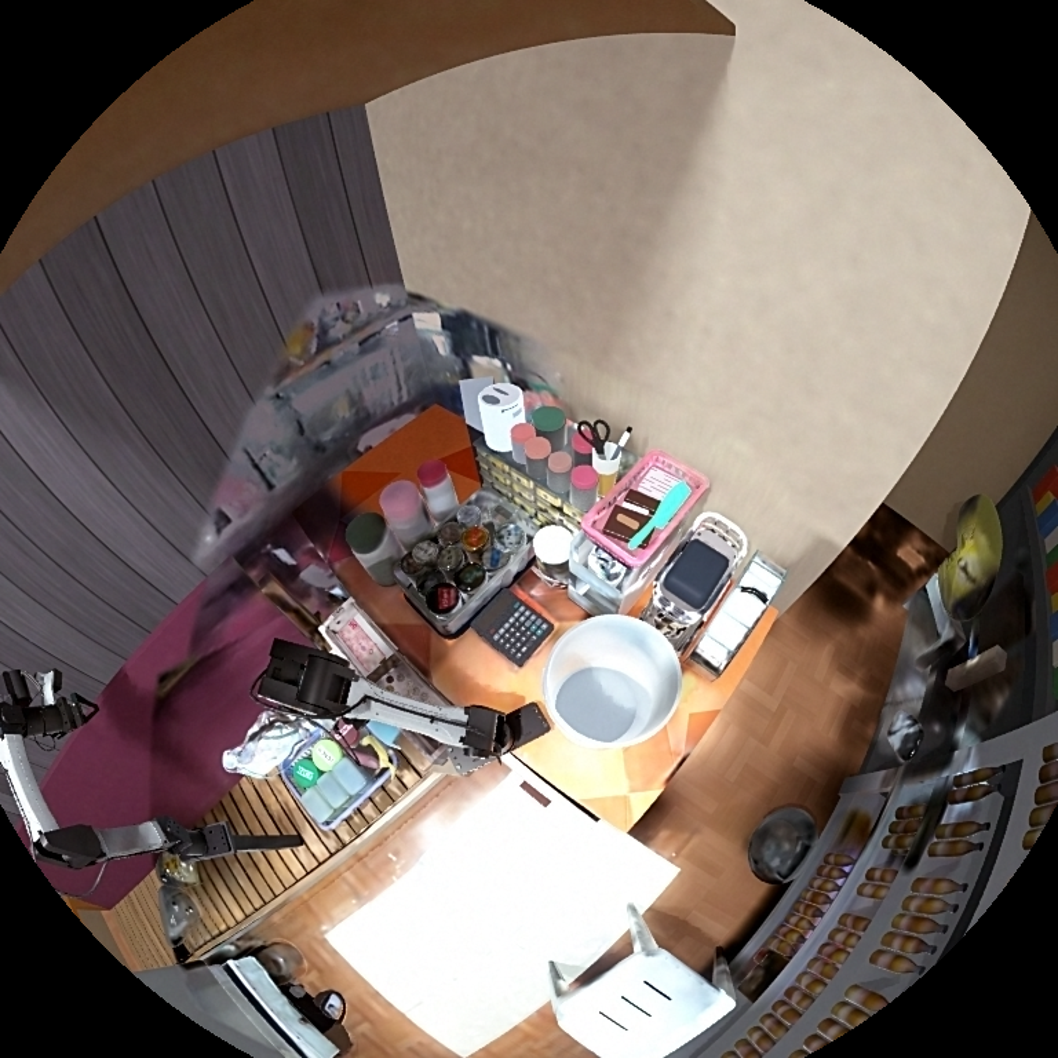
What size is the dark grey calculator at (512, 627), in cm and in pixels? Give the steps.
Physical size ~ 14.3 cm
Opposite edges: (486, 606), (538, 647)
Size in the image = sqrt((538 - 486)**2 + (647 - 606)**2) = 66 px
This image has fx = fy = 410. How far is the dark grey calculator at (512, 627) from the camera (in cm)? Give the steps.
Distance from the camera = focal length * physical size / size in the image = 410 * 14.3 / 66 = 88.8 cm
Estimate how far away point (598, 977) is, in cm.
62.9
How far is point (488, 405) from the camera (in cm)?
78.4
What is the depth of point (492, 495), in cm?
97.2
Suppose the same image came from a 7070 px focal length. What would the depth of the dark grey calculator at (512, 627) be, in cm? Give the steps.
Distance from the camera = focal length * physical size / size in the image = 7070 * 14.3 / 66 = 1531.8 cm
